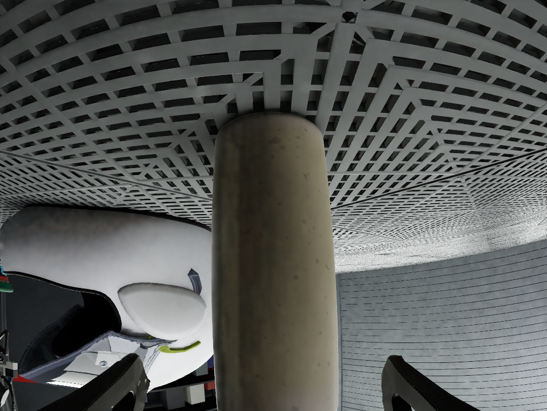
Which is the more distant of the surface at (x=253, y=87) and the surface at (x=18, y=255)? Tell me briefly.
the surface at (x=18, y=255)
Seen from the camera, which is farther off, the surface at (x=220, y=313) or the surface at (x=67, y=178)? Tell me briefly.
Farther: the surface at (x=67, y=178)
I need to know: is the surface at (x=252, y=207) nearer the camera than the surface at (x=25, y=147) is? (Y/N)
Y.
